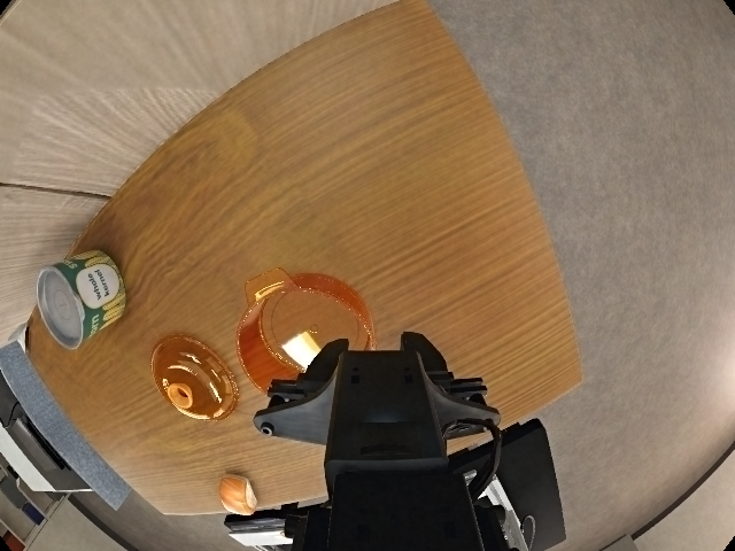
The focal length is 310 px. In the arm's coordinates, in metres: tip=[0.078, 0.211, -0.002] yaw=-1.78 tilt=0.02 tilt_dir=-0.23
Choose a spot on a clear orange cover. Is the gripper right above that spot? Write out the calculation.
Clear orange cover: at (214, 393)
Spot straight below the gripper: (373, 333)
Gap right in the image ≈ -0.122 m
Gap up in the image ≈ -0.056 m
Image right, in the arm's axes = (cos(yaw), sin(yaw)) = (cos(-1.78), sin(-1.78)) = (-0.208, -0.978)
Image up, in the arm's axes = (-sin(yaw), cos(yaw)) = (0.978, -0.208)
Move = gap right · image right + gap up · image up = -0.122 · (-0.208, -0.978) + (-0.056) · (0.978, -0.208) = (-0.029, 0.131) m
Target = tip + move = (0.078, 0.211) + (-0.029, 0.131) = (0.049, 0.342) m
Distance to move = √((-0.029)² + 0.131²) = 0.134 m
Lined up (within 0.02 m)? 0.134 ≥ 0.02, so no
